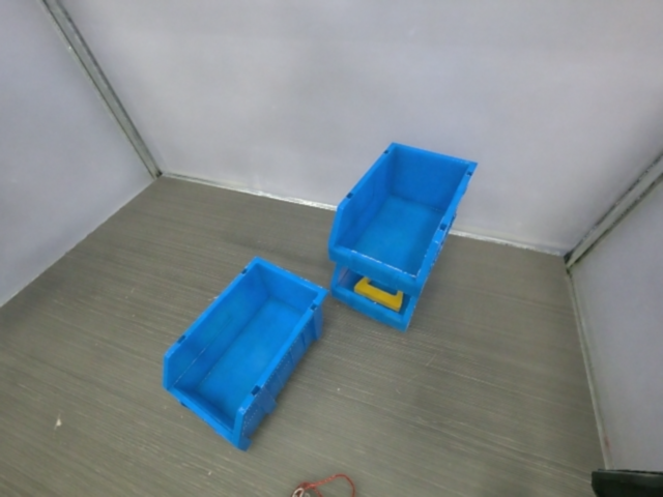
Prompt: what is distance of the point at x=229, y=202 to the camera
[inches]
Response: 31.0

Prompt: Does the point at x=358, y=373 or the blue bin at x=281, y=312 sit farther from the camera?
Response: blue bin at x=281, y=312

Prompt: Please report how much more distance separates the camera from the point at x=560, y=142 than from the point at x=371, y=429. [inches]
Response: 2.9

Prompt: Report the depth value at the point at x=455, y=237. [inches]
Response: 26.1

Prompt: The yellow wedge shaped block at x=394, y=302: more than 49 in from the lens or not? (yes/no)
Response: no

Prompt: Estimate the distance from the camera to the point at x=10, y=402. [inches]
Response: 18.7

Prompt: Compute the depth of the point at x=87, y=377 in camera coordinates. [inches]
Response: 19.5

